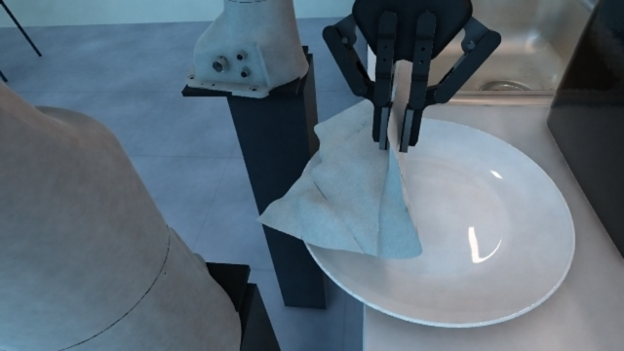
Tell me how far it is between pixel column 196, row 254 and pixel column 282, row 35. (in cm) approx. 37.7 cm
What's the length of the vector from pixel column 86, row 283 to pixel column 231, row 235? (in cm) approx. 130.9 cm
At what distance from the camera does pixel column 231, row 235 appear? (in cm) approx. 145.0 cm
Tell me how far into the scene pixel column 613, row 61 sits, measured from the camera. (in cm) approx. 33.3 cm
